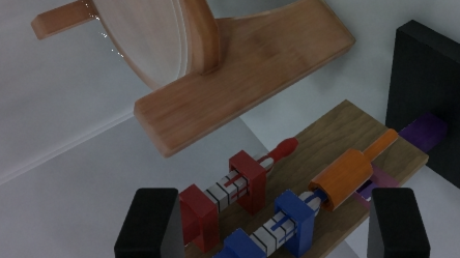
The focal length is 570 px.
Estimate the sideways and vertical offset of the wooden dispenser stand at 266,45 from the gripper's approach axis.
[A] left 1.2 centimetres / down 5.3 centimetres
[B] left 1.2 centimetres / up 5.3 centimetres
A
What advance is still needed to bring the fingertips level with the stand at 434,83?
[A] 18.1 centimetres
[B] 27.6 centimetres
A
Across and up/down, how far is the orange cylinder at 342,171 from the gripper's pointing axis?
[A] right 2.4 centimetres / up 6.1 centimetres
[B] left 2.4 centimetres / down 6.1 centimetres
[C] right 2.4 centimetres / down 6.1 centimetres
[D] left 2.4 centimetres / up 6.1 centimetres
C
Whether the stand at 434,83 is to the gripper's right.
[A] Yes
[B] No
A
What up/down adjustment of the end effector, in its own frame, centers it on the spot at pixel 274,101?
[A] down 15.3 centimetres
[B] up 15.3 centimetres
A
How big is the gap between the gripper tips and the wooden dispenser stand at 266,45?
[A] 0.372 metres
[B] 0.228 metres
B
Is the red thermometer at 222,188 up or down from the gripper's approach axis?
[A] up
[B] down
B
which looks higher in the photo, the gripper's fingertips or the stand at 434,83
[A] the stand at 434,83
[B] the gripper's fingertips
A
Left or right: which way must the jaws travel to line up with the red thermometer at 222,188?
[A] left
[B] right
A
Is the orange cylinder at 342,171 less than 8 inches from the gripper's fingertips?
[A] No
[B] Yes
B
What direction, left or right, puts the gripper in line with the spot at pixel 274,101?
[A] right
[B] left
B
